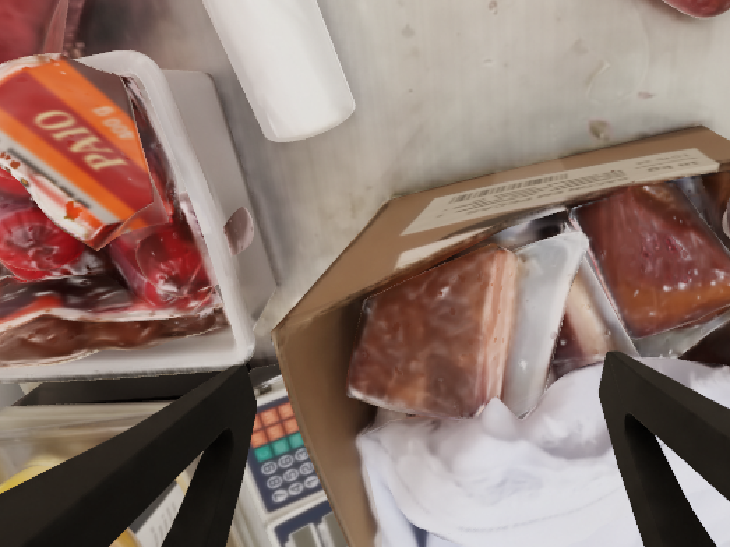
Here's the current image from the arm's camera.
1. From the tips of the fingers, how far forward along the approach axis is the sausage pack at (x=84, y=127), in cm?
14.6
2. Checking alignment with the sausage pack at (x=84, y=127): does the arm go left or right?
left
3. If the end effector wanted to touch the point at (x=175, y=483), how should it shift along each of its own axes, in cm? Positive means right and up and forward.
[-21.0, -27.6, 17.7]
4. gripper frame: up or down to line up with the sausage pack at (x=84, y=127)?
up
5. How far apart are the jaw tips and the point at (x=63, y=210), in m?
0.187
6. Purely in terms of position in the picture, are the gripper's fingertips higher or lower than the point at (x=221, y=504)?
Higher
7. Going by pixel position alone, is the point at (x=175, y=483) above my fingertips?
No
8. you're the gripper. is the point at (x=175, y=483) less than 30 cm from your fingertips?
No
